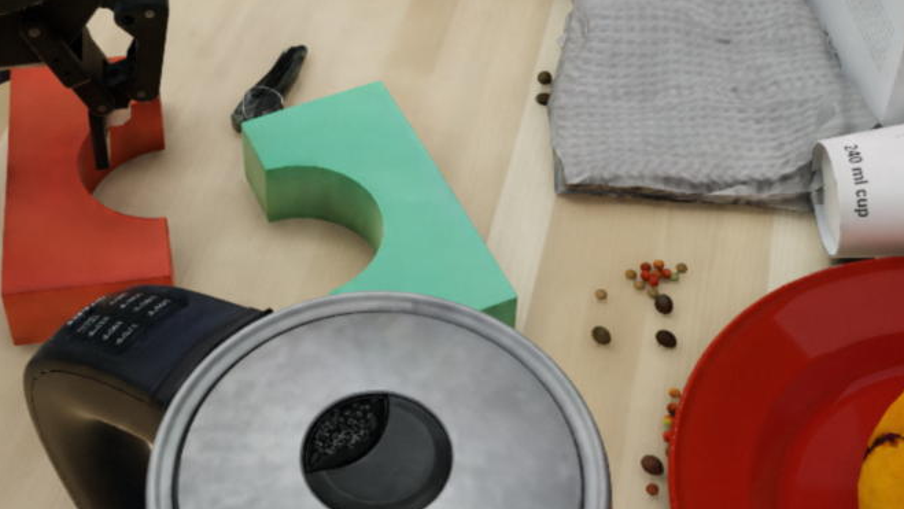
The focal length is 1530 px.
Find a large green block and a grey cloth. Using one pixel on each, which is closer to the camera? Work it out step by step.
Large green block: at (294, 161), depth ~ 72.6 cm
Grey cloth: at (667, 43), depth ~ 79.9 cm
Compare the depths: 72.6 < 79.9
Answer: large green block
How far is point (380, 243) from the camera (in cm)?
71.3
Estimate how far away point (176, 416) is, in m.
0.40
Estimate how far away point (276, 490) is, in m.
0.38
